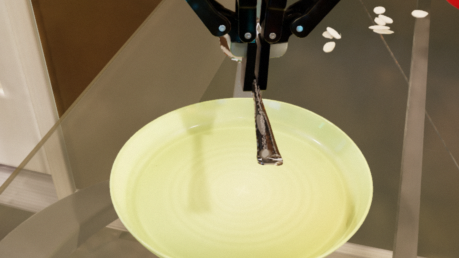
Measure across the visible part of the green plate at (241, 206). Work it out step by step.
True span ≈ 18.7 cm
Edges: (110, 189), (372, 189)
Span in the image = 372 − 110 = 262 px
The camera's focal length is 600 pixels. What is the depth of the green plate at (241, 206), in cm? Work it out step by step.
Depth = focal length × true span / span in the image = 600 × 18.7 / 262 = 42.8 cm
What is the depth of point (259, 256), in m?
0.40
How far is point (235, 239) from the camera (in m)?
0.41
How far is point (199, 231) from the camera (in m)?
0.41
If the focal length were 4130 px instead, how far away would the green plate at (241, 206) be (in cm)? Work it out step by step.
Depth = focal length × true span / span in the image = 4130 × 18.7 / 262 = 294.8 cm
